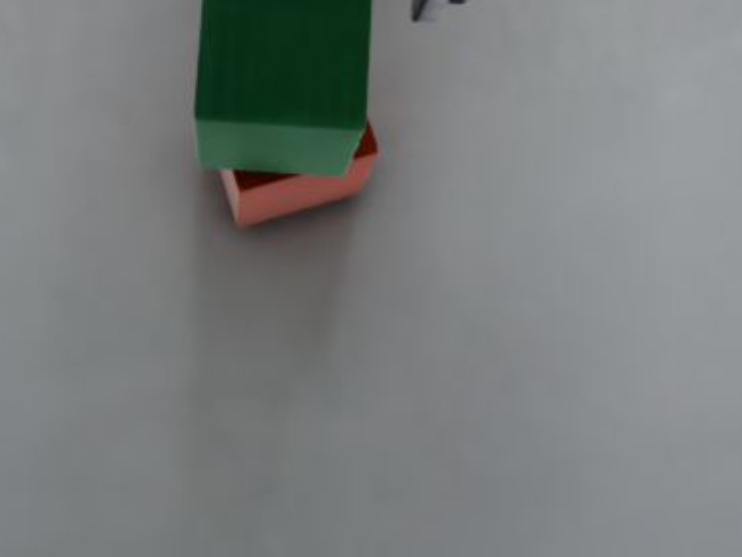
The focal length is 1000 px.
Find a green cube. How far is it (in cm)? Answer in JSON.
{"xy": [278, 40], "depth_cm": 28.7}
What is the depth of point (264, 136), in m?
0.295
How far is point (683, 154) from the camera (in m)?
0.388
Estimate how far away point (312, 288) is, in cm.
37.8
